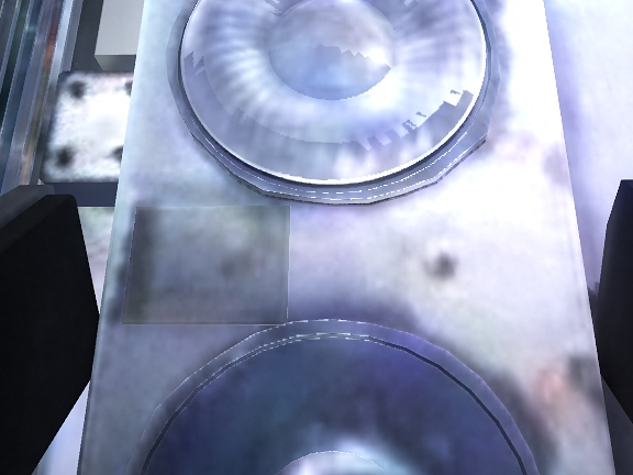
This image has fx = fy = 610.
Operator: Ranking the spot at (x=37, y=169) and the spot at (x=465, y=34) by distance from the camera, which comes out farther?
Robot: The spot at (x=37, y=169) is further.
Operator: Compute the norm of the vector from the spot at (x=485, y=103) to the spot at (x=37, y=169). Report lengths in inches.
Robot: It comes to 10.6 inches.
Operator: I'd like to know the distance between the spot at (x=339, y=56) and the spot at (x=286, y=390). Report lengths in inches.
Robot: It's about 1.8 inches.
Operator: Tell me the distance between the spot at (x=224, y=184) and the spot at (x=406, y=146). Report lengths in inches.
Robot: 1.0 inches or so.
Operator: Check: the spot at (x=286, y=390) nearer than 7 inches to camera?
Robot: yes
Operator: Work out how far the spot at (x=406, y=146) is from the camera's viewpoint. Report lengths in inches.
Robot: About 3.2 inches.
